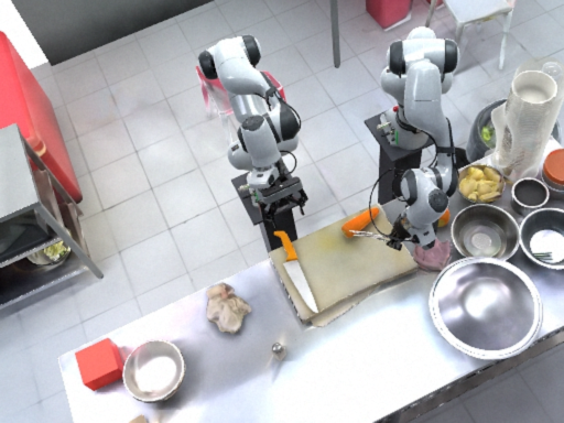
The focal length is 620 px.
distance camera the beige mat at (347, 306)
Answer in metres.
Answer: 2.21 m.
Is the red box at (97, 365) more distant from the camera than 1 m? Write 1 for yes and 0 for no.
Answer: 1
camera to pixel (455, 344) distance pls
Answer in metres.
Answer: 1.98 m.
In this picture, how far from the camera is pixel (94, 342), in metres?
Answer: 2.26 m.
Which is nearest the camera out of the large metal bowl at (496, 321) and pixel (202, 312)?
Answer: The large metal bowl at (496, 321).
